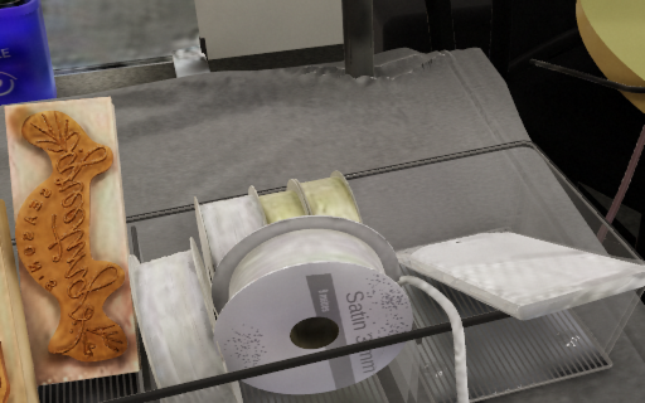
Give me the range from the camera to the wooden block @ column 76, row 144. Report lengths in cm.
40.5
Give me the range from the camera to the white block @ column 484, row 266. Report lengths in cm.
40.5
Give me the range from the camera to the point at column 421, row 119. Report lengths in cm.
60.5
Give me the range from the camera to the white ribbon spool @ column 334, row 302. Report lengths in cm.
33.1
